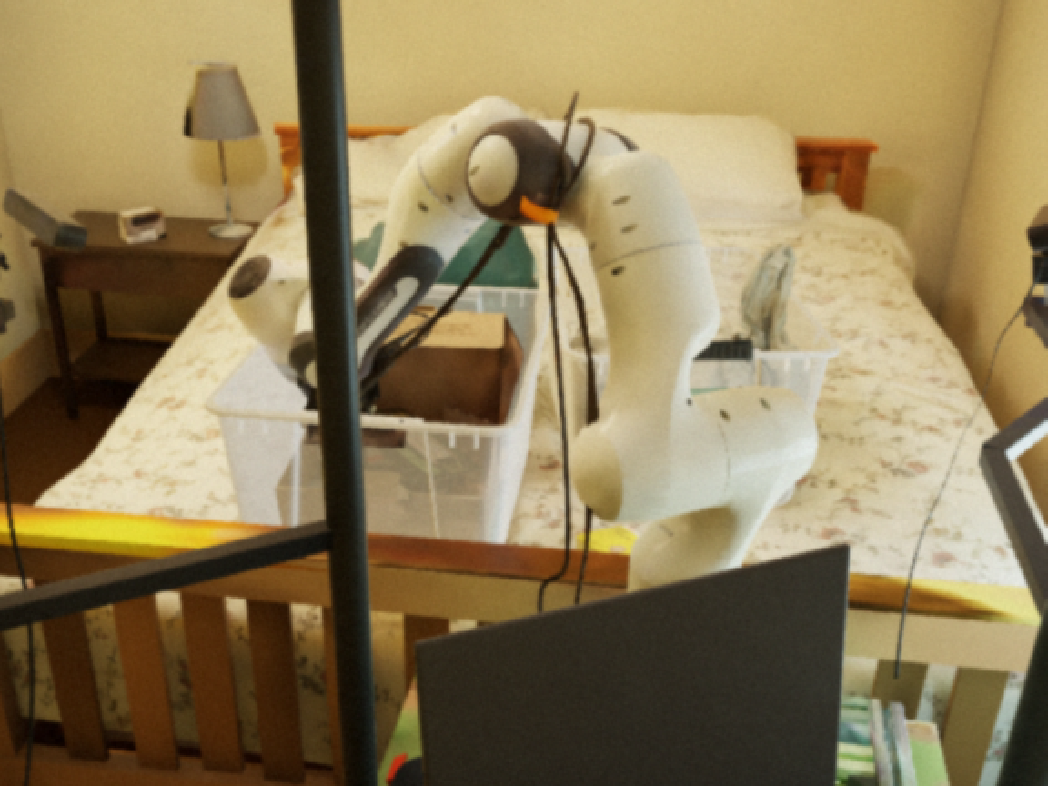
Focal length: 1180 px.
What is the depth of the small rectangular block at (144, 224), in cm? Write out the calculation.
Real size ≈ 12.7 cm
Endpoints: (120, 228), (165, 221)
Size in the image = √((165 - 120)² + (228 - 221)²) = 46 px
Depth = focal length × real size / size in the image = 1180 × 12.7 / 46 = 325.8 cm
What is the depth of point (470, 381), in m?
1.870
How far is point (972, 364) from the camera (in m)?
2.966
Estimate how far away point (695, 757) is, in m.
0.845
